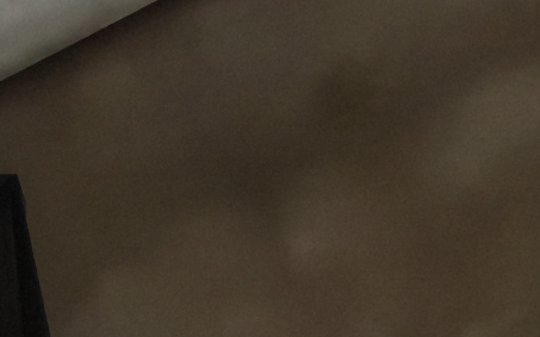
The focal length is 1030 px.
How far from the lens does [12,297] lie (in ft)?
0.200

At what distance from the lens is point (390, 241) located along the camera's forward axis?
0.140 metres

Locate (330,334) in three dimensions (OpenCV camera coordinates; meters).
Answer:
(0.009, 0.023, 0.144)

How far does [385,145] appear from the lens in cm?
13.5

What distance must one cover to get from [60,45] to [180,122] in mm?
20

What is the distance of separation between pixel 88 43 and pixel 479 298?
0.063m

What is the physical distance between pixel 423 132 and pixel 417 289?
0.075 feet

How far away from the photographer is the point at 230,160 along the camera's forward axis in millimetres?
136

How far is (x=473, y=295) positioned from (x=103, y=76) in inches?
2.31

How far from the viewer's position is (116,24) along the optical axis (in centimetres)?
13.0

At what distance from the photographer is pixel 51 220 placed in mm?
139

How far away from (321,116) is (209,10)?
2.0 centimetres

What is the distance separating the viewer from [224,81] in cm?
13.2

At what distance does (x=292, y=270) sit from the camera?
5.55 inches

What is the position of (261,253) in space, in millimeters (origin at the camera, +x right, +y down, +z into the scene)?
(-1, 12, 140)

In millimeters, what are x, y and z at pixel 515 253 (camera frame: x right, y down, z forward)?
(34, 12, 140)

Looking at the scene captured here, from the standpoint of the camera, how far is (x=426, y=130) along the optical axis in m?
0.134

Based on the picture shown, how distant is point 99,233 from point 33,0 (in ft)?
0.114
